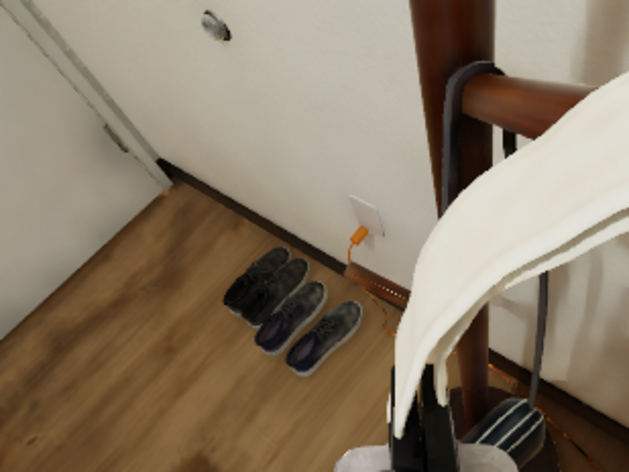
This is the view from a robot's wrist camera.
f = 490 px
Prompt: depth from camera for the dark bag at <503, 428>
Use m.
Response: About 0.64 m

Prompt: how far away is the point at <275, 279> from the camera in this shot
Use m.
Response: About 1.56 m

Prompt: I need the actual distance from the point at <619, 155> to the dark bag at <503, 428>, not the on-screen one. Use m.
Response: About 0.69 m

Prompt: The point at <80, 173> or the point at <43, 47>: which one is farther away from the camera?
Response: The point at <80, 173>

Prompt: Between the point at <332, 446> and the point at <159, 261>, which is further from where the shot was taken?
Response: The point at <159, 261>

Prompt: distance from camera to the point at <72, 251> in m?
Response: About 1.88 m

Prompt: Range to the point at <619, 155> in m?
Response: About 0.06 m

